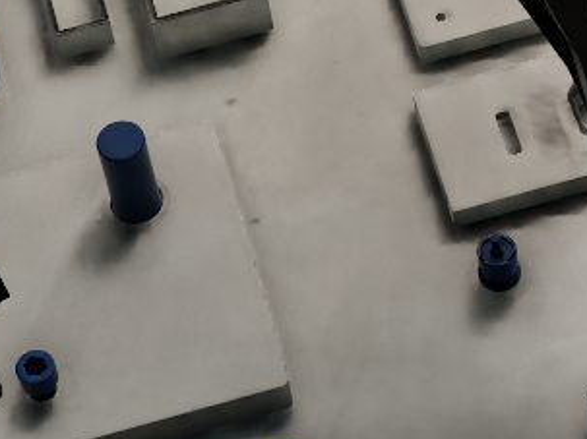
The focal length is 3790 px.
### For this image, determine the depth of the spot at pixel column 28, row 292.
1.20 m

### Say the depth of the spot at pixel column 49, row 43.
1.27 m

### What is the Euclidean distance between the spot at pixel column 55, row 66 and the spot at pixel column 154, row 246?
0.09 m

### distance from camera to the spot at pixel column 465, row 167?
1.22 m

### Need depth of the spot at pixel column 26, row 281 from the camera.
1.21 m

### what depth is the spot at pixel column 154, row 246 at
1.21 m

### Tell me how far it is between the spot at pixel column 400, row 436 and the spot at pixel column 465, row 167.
0.10 m

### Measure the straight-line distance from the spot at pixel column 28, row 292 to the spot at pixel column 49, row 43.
0.11 m

